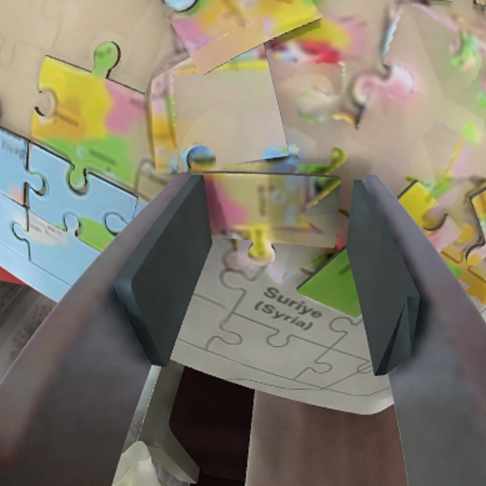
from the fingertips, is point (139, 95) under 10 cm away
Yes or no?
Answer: yes
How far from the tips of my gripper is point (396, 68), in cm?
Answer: around 5 cm
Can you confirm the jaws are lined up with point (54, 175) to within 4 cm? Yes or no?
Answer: no
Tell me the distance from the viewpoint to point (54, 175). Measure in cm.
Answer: around 8 cm
